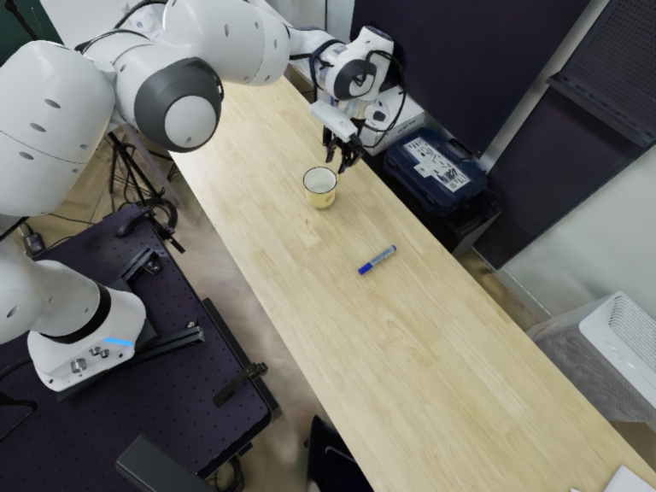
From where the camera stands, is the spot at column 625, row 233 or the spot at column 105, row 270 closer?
spot at column 105, row 270
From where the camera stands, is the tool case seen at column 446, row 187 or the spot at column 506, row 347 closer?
spot at column 506, row 347
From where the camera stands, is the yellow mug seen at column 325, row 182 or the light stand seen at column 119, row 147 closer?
yellow mug
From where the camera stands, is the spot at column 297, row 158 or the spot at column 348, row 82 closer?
spot at column 348, row 82
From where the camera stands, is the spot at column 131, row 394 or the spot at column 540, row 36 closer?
spot at column 131, row 394
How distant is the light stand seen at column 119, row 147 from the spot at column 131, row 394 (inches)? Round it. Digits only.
45
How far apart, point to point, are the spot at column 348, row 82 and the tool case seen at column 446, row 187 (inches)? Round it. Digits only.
30
